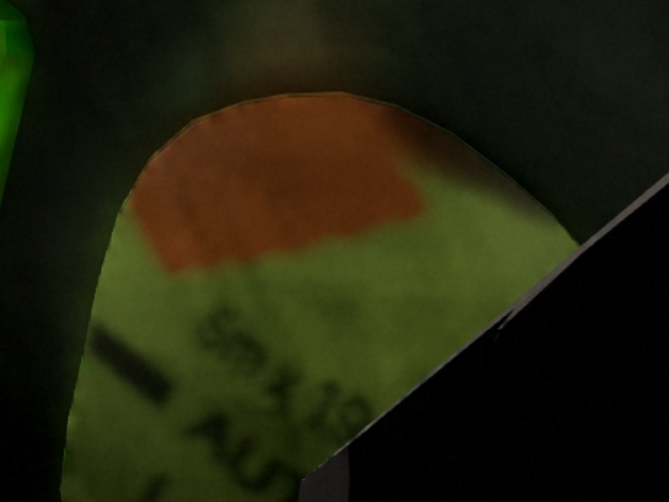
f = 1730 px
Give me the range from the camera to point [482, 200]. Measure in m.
about 0.11 metres
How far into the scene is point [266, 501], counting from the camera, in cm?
about 12 centimetres
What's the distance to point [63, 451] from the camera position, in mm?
about 120 millimetres
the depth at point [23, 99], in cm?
about 11 centimetres
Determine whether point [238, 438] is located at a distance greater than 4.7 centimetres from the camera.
yes
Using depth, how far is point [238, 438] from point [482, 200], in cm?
about 2 centimetres
